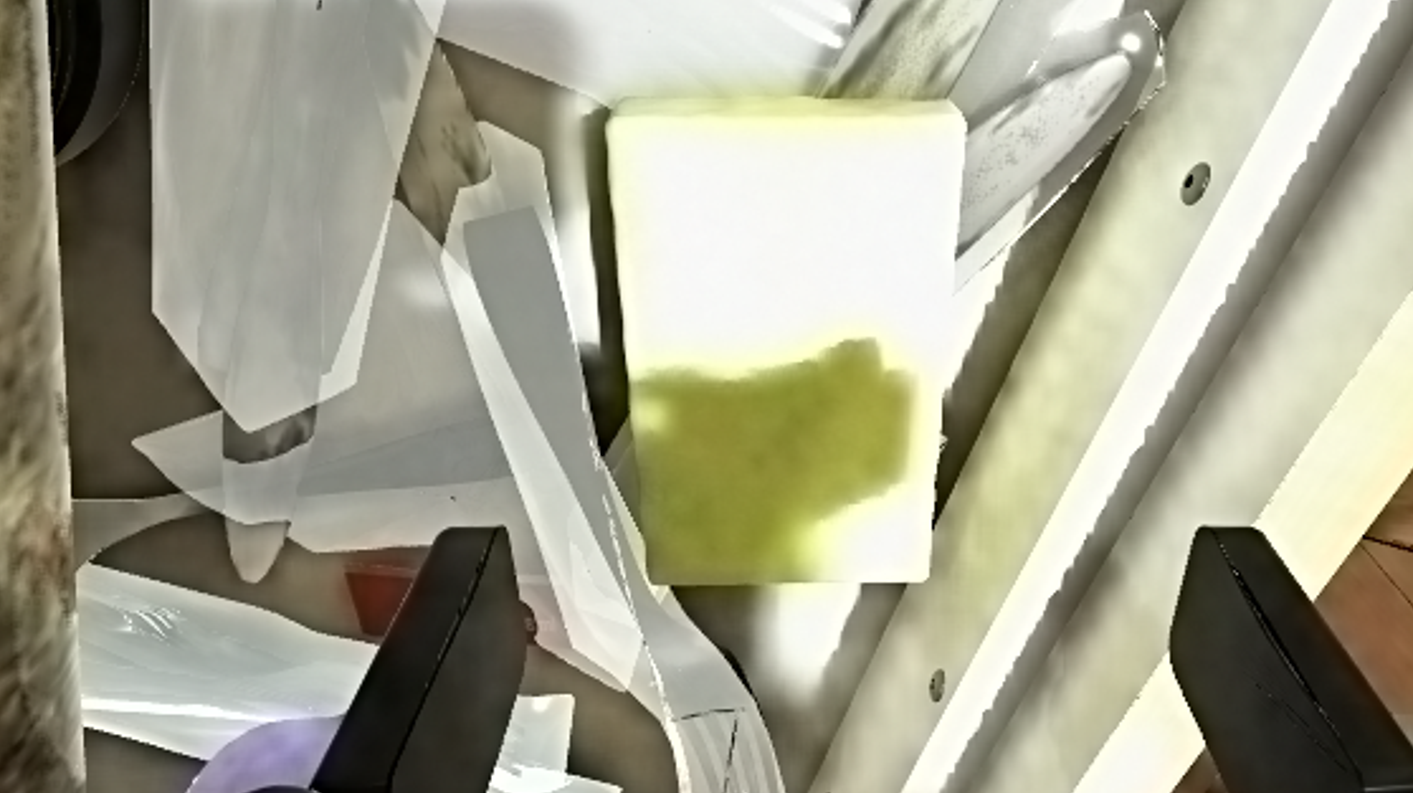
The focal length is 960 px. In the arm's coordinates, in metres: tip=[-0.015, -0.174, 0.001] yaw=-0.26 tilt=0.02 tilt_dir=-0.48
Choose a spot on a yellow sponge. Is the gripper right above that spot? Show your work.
Yellow sponge: pixel (750, 404)
Going straight down, the gripper lands at: (820, 291)
Error right in the image ≈ -0.015 m
Error up in the image ≈ -0.027 m
Image right, in the arm's axes = (cos(yaw), sin(yaw)) = (cos(-0.26), sin(-0.26)) = (0.966, -0.257)
Image up, in the arm's axes = (-sin(yaw), cos(yaw)) = (0.257, 0.966)
Move = error right × image right + error up × image up = -0.015 × (0.966, -0.257) + (-0.027) × (0.257, 0.966) = (-0.021, -0.022) m
Goal = tip + move = (-0.015, -0.174) + (-0.021, -0.022) = (-0.036, -0.196) m
Distance to move = √((-0.021)² + (-0.022)²) = 0.030 m
Lined up (within 0.02 m)? 0.030 ≥ 0.02, so no
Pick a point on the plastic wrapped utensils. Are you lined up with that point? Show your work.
Plastic wrapped utensils: pixel (976, 8)
Going straight down, the gripper lands at: (820, 291)
Error right in the image ≈ 0.030 m
Error up in the image ≈ 0.051 m
Image right, in the arm's axes = (cos(yaw), sin(yaw)) = (cos(-0.26), sin(-0.26)) = (0.966, -0.257)
Image up, in the arm's axes = (-sin(yaw), cos(yaw)) = (0.257, 0.966)
Move = error right × image right + error up × image up = 0.030 × (0.966, -0.257) + 0.051 × (0.257, 0.966) = (0.042, 0.042) m
Goal = tip + move = (-0.015, -0.174) + (0.042, 0.042) = (0.027, -0.132) m
Distance to move = √(0.042² + 0.042²) = 0.059 m
Lined up (within 0.02 m)? 0.059 ≥ 0.02, so no
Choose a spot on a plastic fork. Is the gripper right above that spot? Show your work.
Plastic fork: pixel (581, 545)
Going straight down, the gripper lands at: (820, 291)
Error right in the image ≈ -0.056 m
Error up in the image ≈ -0.068 m
Image right, in the arm's axes = (cos(yaw), sin(yaw)) = (cos(-0.26), sin(-0.26)) = (0.966, -0.257)
Image up, in the arm's axes = (-sin(yaw), cos(yaw)) = (0.257, 0.966)
Move = error right × image right + error up × image up = -0.056 × (0.966, -0.257) + (-0.068) × (0.257, 0.966) = (-0.072, -0.051) m
Goal = tip + move = (-0.015, -0.174) + (-0.072, -0.051) = (-0.087, -0.225) m
Distance to move = √((-0.072)² + (-0.051)²) = 0.088 m
Lined up (within 0.02 m)? 0.088 ≥ 0.02, so no
